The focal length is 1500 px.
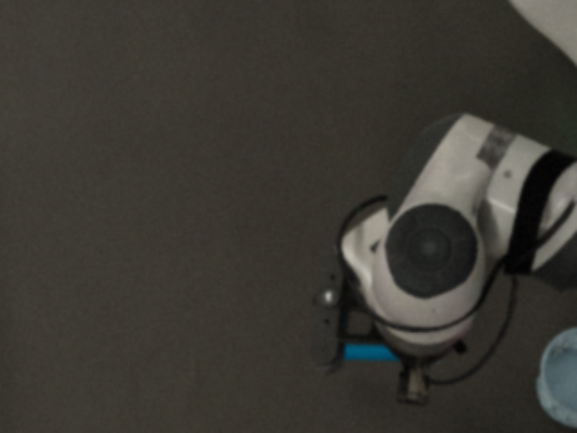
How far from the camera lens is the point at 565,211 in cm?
114.1

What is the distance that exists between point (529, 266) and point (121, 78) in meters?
0.666

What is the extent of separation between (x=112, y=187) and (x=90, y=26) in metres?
0.199

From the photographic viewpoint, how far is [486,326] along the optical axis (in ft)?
5.188

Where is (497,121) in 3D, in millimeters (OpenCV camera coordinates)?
(225, -103, 1648)

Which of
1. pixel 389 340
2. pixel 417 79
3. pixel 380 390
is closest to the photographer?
pixel 389 340

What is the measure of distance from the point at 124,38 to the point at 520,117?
1.481ft

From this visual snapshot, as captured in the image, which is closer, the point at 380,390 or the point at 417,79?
the point at 380,390

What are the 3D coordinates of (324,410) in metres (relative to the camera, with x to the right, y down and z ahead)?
(0.037, 0.202, 1.566)

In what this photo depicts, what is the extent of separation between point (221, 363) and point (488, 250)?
1.532 feet

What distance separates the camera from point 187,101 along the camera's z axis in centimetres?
168.1

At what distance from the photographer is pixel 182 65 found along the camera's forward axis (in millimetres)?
1695

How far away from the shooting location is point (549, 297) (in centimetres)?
158.6

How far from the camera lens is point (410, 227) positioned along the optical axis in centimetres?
113.2

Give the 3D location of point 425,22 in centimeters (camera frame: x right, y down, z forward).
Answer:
(15.1, -21.6, 168.9)

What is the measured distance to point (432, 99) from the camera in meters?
1.661

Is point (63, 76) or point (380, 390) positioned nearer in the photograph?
point (380, 390)

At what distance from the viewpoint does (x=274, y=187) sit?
1.644 m

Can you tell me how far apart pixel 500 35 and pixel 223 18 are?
30.9 centimetres

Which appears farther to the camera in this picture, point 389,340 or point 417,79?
point 417,79

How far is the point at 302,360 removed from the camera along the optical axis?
1.584m

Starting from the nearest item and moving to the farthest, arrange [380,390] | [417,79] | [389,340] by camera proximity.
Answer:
[389,340], [380,390], [417,79]

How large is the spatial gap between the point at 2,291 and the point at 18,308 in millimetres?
27
